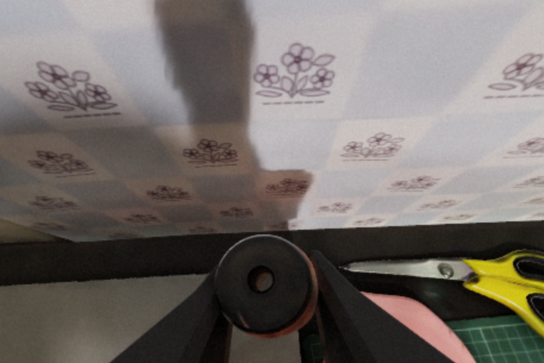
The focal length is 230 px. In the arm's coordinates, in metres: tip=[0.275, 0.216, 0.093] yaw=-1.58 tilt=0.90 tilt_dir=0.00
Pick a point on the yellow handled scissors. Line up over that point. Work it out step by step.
Yellow handled scissors: pixel (511, 296)
Where the gripper would land: (274, 274)
Error right in the picture ≈ 0.209 m
Error up in the picture ≈ -0.023 m
Picture right, in the arm's axes = (cos(yaw), sin(yaw)) = (cos(-1.58), sin(-1.58)) = (-0.009, -1.000)
Picture up, in the arm's axes = (-sin(yaw), cos(yaw)) = (1.000, -0.009)
Move = error right × picture right + error up × picture up = 0.209 × (-0.009, -1.000) + (-0.023) × (1.000, -0.009) = (-0.025, -0.209) m
Goal = tip + move = (0.275, 0.216) + (-0.025, -0.209) = (0.250, 0.007) m
Distance to move = √((-0.025)² + (-0.209)²) = 0.210 m
Already lined up (within 0.02 m)? 0.210 ≥ 0.02, so no
